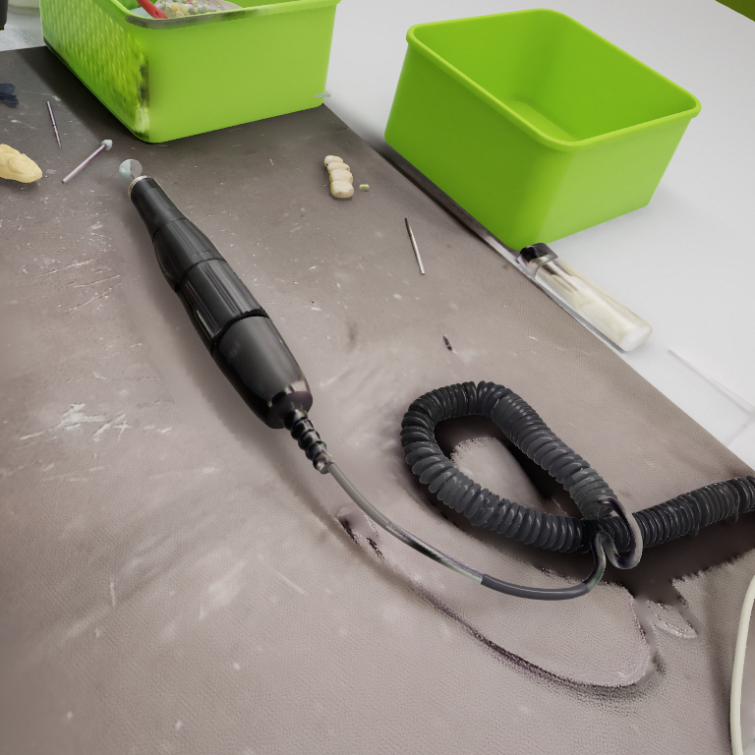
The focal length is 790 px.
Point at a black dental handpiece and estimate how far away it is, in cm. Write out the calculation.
Location: (203, 266)
Edge pixels: (198, 335), (255, 297)
Size in pixels = sqrt((255 - 198)**2 + (335 - 297)**2) = 69 px
True size ~ 2.8 cm
Distance = focal length * true size / size in pixels = 790 * 2.8 / 69 = 32.1 cm
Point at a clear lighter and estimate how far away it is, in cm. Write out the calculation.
Location: (590, 302)
Edge pixels: (522, 249), (643, 341)
Size in pixels = sqrt((643 - 522)**2 + (341 - 249)**2) = 152 px
True size ~ 8.1 cm
Distance = focal length * true size / size in pixels = 790 * 8.1 / 152 = 42.1 cm
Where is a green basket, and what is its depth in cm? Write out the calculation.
Location: (588, 128)
Edge pixels: (407, 47), (650, 201)
Size in pixels = sqrt((650 - 407)**2 + (201 - 47)**2) = 288 px
True size ~ 17.5 cm
Distance = focal length * true size / size in pixels = 790 * 17.5 / 288 = 48.0 cm
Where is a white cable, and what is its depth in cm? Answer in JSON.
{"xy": [733, 700], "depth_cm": 27.2}
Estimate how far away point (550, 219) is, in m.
0.427
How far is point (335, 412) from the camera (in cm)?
32.7
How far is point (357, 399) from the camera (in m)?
0.334
